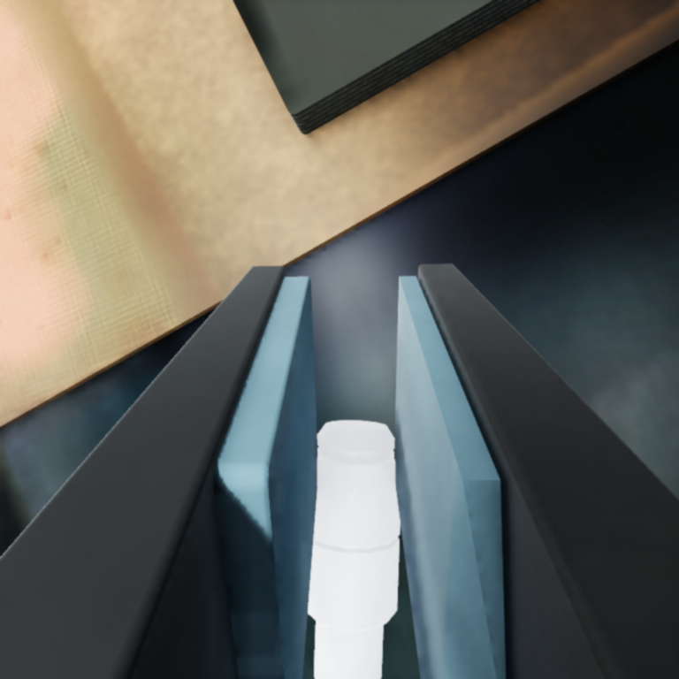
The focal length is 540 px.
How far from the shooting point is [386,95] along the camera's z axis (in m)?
0.121

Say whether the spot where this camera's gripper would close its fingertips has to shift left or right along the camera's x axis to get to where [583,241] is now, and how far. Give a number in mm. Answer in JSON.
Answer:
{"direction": "right", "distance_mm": 50}

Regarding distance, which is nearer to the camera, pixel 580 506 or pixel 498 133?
pixel 580 506

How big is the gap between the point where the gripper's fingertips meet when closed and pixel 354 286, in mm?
56

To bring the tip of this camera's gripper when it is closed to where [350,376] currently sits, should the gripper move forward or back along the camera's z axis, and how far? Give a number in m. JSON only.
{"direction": "forward", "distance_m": 0.052}

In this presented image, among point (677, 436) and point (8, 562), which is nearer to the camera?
point (8, 562)

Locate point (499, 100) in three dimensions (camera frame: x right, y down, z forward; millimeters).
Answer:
(34, -52, 116)

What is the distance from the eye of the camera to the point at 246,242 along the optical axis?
0.125 m

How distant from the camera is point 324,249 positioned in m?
0.125

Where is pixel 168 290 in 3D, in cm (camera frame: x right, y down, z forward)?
(-4.1, -1.2, 12.8)

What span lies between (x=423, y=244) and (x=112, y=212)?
0.250ft

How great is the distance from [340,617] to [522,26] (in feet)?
0.394

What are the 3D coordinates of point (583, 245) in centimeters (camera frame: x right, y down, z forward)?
(5.2, -2.0, 11.4)

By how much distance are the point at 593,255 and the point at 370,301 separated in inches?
1.89

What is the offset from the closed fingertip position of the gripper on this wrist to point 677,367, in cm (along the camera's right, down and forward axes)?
(6.6, 0.0, 3.9)

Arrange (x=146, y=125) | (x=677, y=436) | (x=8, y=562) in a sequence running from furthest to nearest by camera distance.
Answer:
(x=146, y=125) → (x=677, y=436) → (x=8, y=562)

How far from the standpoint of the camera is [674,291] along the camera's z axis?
110 millimetres

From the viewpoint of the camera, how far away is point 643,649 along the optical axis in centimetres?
1.8

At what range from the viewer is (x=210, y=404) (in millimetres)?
34

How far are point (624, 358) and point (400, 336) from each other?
0.070m

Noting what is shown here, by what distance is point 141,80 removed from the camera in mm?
134

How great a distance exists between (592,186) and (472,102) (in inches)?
1.24

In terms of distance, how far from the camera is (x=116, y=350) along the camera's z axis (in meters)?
0.130

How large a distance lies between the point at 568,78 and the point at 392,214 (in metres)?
0.046

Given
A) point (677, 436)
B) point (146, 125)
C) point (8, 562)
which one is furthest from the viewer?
point (146, 125)

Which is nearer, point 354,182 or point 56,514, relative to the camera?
point 56,514

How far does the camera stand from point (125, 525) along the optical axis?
2.4 cm
